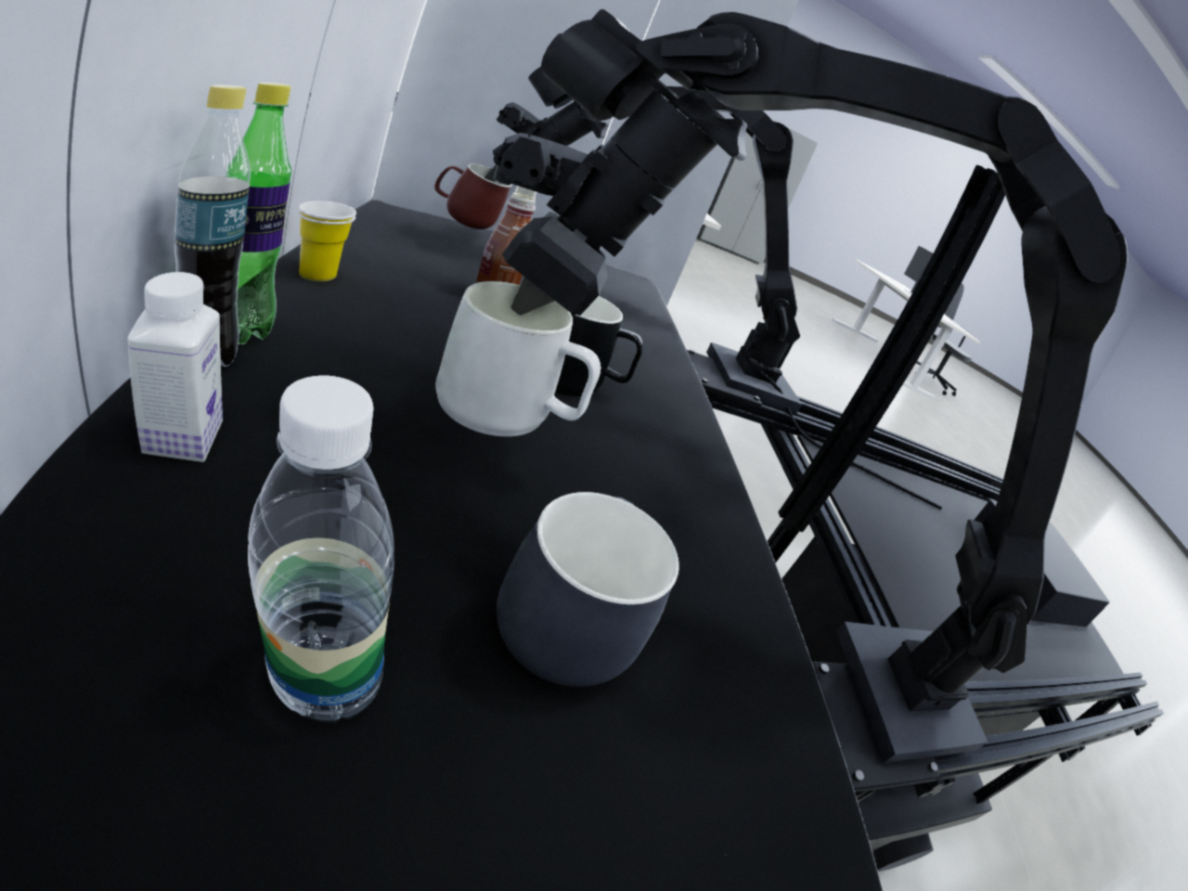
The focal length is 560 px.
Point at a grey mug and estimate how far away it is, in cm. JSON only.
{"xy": [602, 554], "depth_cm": 34.9}
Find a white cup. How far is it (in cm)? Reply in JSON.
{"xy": [485, 362], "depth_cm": 37.4}
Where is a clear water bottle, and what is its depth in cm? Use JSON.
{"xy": [316, 666], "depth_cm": 19.6}
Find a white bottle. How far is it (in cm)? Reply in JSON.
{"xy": [173, 424], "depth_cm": 30.6}
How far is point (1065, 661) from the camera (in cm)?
61.0
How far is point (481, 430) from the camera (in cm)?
40.4
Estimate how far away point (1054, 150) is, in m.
0.21
